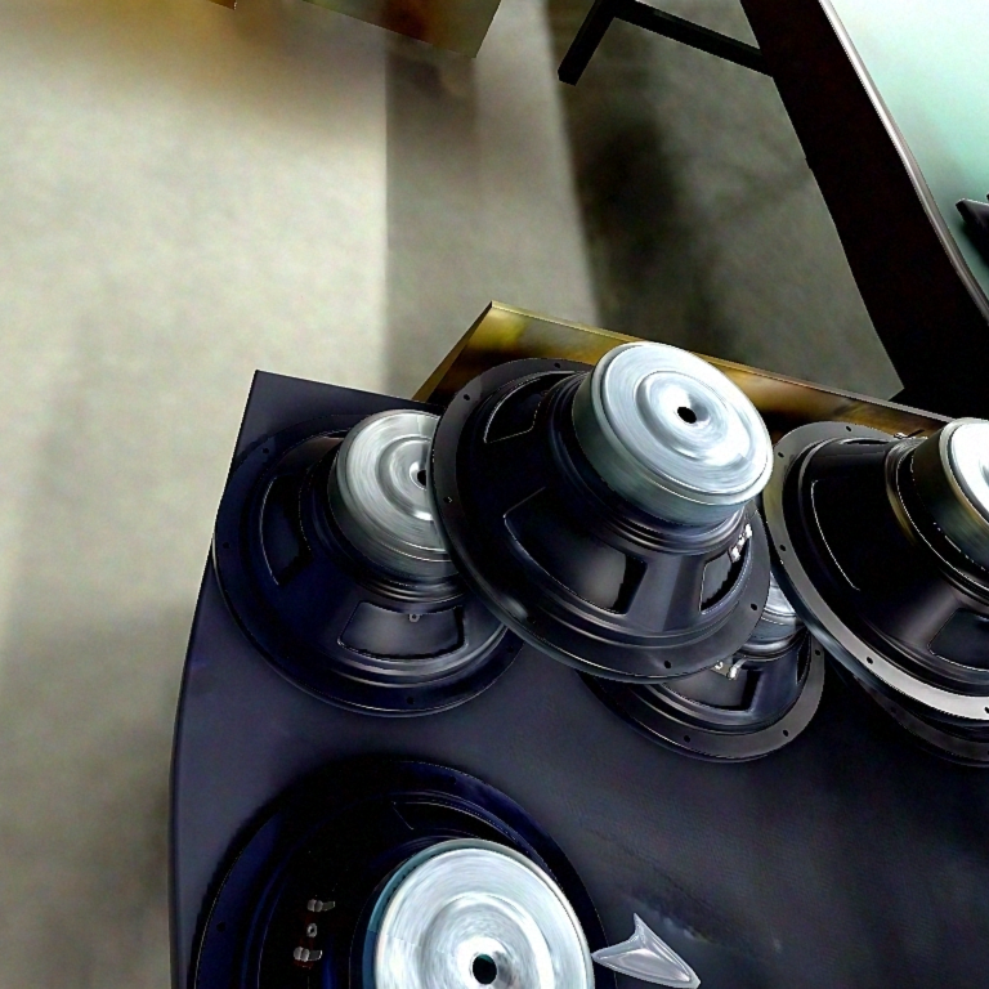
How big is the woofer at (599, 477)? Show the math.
Real size ≈ 15.6 cm
Edges: (599, 359), (599, 677)
Size in pixels = 677 − 359 = 318 px
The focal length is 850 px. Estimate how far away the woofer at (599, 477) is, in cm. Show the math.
Distance from the camera = focal length × real size ÷ size in pixels = 850 × 15.6 ÷ 318 = 41.7 cm
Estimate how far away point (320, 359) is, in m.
1.52
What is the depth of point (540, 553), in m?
0.43
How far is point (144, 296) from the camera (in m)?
1.47
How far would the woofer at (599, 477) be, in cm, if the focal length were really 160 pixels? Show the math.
Distance from the camera = focal length × real size ÷ size in pixels = 160 × 15.6 ÷ 318 = 7.8 cm
